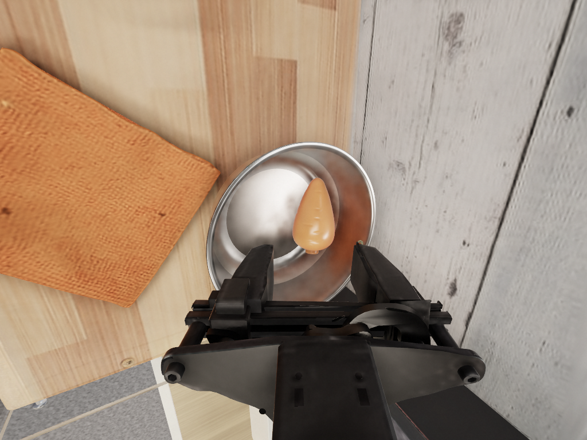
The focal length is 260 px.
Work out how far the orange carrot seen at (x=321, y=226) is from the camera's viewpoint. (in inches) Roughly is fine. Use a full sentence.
From the viewpoint of this photo, the orange carrot seen at (x=321, y=226) is 7 in away.
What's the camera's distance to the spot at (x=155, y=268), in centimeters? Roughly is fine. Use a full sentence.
The z-distance from the camera to the spot at (x=155, y=268) is 17 cm.
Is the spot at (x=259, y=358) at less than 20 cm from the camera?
Yep
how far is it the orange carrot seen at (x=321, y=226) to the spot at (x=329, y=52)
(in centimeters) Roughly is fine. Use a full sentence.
From the orange carrot seen at (x=321, y=226) to the spot at (x=329, y=52) it is 12 cm.
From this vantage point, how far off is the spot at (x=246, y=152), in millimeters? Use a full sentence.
Along the camera's viewing axis, the spot at (x=246, y=152) is 177 mm out.
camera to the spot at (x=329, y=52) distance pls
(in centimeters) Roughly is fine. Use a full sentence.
Along the camera's viewing axis, the spot at (x=329, y=52) is 18 cm out.
